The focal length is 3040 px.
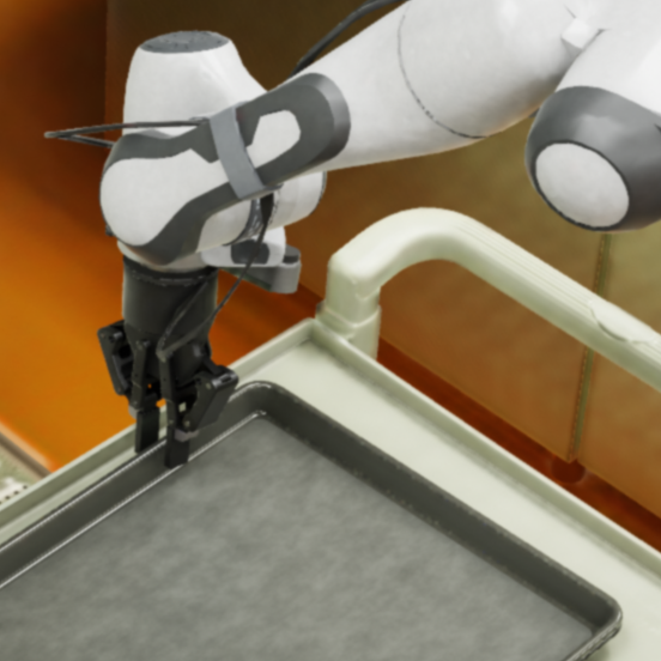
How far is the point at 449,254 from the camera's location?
260.4 centimetres

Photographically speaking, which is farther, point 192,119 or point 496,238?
point 496,238

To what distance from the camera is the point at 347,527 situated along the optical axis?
2.45 meters

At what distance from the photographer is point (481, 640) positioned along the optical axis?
7.748 ft

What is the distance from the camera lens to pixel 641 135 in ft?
6.31

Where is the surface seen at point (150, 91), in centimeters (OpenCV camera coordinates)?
(-13.7, -18.1, 229.9)

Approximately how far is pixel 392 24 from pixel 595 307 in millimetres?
516

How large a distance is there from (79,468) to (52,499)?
0.04m

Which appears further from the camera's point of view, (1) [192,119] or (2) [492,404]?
(2) [492,404]

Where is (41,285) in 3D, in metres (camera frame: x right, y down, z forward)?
(-0.387, -0.060, 4.061)

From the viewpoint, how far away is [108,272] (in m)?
4.09

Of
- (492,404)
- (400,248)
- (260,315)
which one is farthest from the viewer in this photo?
(260,315)

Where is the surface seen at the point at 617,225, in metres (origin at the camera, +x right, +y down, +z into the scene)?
(0.185, -0.068, 1.960)

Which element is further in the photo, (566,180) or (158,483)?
(158,483)

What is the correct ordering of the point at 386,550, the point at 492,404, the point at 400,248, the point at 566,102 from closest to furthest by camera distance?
the point at 566,102 < the point at 386,550 < the point at 400,248 < the point at 492,404

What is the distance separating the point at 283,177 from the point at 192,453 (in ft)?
1.44

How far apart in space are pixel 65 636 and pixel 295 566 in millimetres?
198

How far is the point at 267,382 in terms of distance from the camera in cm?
254.1

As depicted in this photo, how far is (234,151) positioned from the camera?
2132 millimetres

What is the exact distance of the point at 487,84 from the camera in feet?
6.62

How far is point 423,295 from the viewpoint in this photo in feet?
12.05

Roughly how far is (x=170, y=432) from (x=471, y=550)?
0.850 ft

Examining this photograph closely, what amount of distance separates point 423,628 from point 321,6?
1355 millimetres
